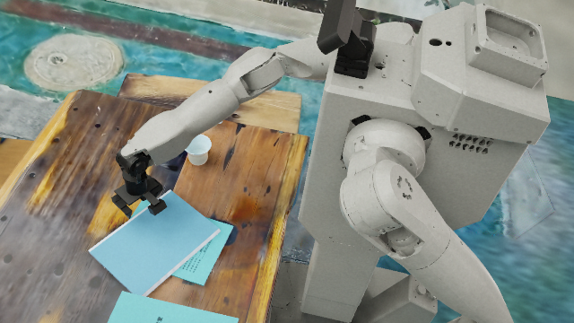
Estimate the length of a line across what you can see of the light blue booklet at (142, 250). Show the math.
True size ≈ 29.8 cm
Endpoints: (114, 276), (192, 207)
Apparent size = sqrt((192 - 114)^2 + (276 - 207)^2) = 104 px
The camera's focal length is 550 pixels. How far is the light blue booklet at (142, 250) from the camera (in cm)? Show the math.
Depth = focal length * true size / apparent size = 550 * 29.8 / 104 = 157.6 cm
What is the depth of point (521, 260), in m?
2.496
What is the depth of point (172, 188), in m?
1.719
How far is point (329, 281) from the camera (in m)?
1.474
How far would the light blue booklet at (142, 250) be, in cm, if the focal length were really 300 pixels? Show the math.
Depth = focal length * true size / apparent size = 300 * 29.8 / 104 = 86.0 cm
